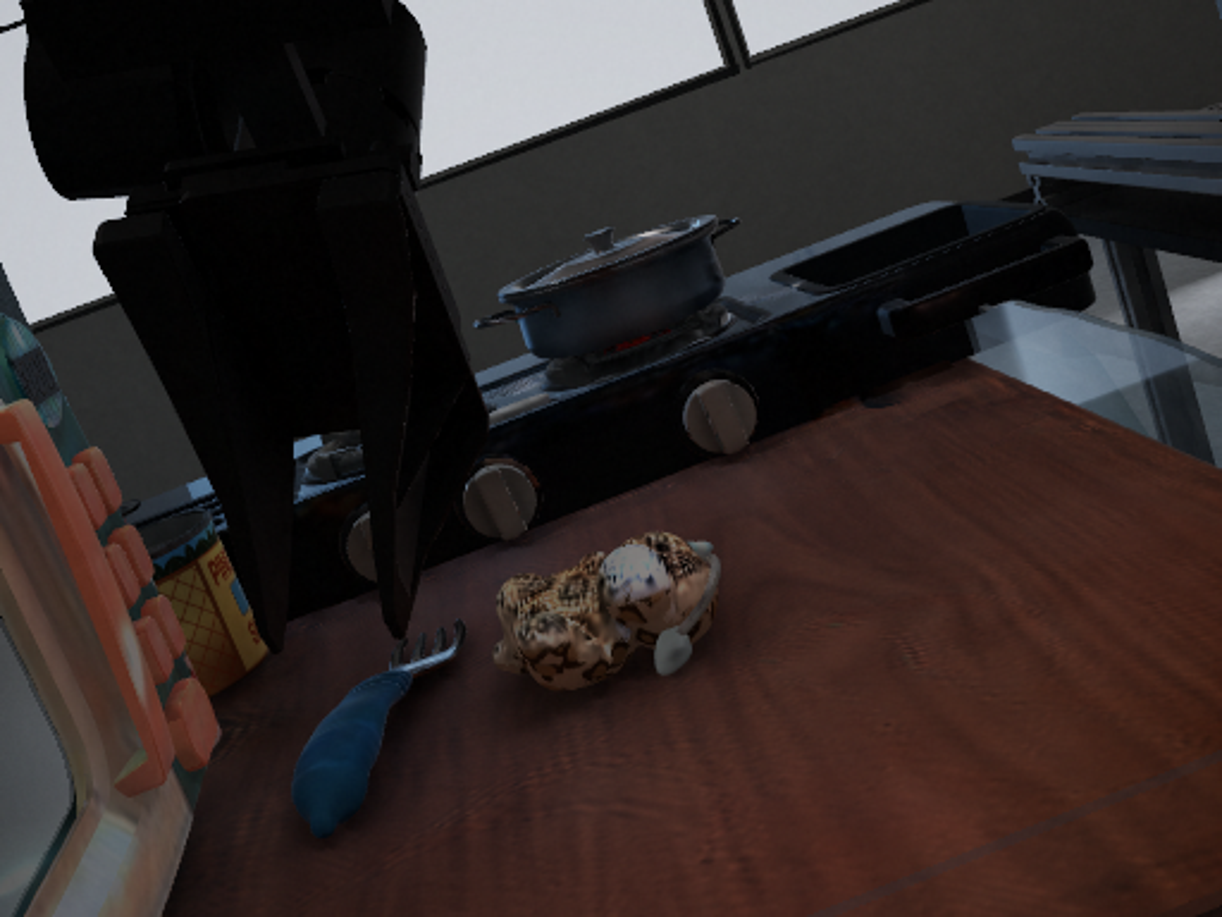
Query: Out of the silver pot lid and the blue handled fork, which is closer in?
a: the blue handled fork
b: the silver pot lid
Result: a
Query: Work out which of the small spotted animal toy at (557, 636) and the cooking pot at (650, 278) is closer to the camera.
a: the cooking pot
b: the small spotted animal toy
Result: b
Query: Give an estimate of the distance between the blue handled fork at (340, 731) and the silver pot lid at (614, 256).
a: 57.9cm
b: 28.9cm
Result: b
Query: Can you estimate how wide the stove knob at (511, 512) actually is?
a: 1.7cm
b: 2.9cm
c: 4.8cm
Result: b
